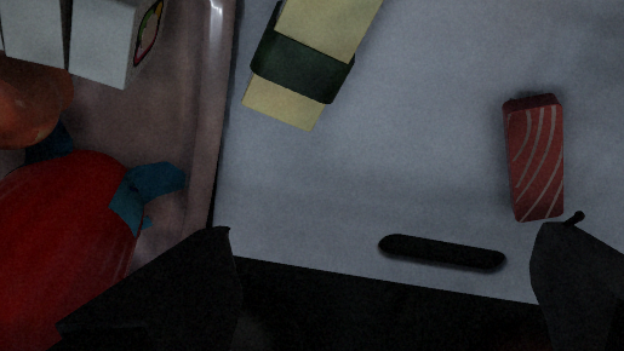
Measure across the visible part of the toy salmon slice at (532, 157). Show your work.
Real size ≈ 2.8 cm
Edge pixels: (506, 160), (563, 155)
Size in pixels = √((563 - 506)² + (160 - 155)²) = 57 px
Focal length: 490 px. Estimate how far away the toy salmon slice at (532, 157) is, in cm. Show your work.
Depth = focal length × real size / size in pixels = 490 × 2.8 / 57 = 24.1 cm
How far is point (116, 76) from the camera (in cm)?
19.0
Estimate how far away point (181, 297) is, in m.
0.07
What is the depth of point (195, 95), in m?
0.24
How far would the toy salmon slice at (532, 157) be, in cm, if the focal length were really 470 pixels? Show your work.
Depth = focal length × real size / size in pixels = 470 × 2.8 / 57 = 23.1 cm
